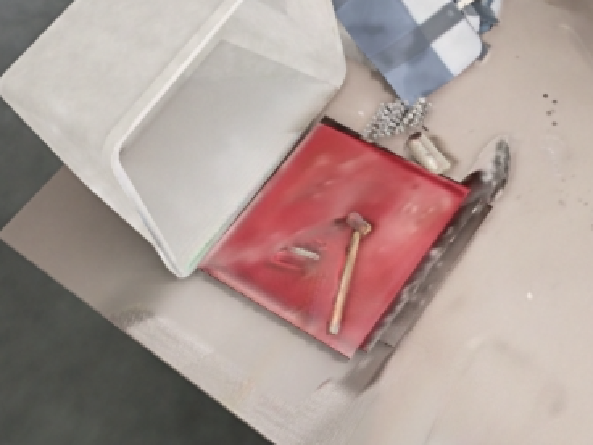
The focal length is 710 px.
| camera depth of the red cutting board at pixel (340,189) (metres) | 1.68 |
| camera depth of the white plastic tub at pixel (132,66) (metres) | 1.37 |
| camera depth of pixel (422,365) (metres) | 1.52 |
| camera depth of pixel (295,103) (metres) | 1.84 |
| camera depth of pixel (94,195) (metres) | 1.81 |
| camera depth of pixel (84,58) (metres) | 1.43 |
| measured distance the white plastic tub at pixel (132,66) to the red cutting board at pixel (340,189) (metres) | 0.56 |
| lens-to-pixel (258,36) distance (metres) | 1.92 |
